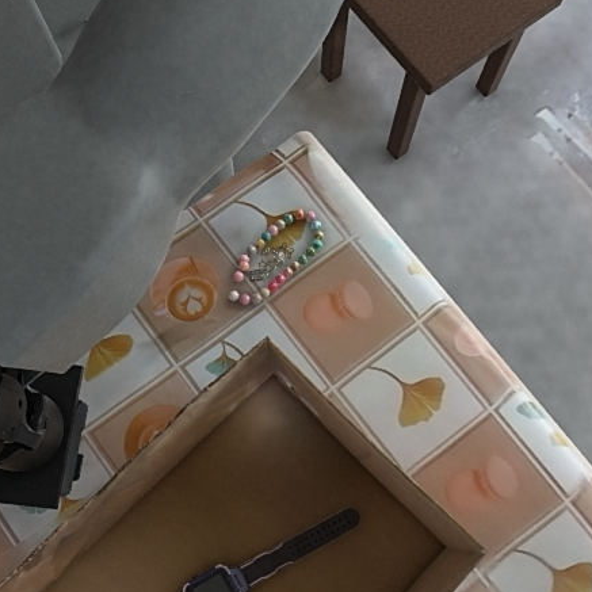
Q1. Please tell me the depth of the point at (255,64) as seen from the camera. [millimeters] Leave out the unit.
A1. 367

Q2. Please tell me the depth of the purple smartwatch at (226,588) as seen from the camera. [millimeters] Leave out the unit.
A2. 554

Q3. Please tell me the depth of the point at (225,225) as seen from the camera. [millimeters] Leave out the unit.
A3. 677

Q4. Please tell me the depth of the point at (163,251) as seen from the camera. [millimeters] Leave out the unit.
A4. 407

